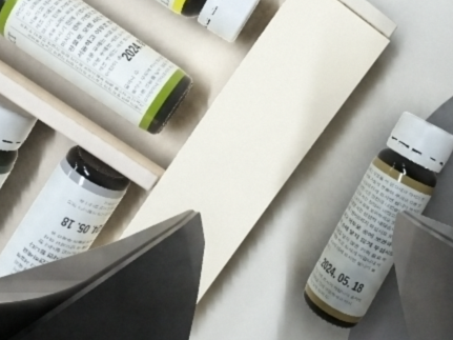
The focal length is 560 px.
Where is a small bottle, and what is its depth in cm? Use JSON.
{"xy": [375, 208], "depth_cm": 19.1}
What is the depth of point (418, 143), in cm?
18.8
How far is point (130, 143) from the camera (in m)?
0.205
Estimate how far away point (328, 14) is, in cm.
17.6
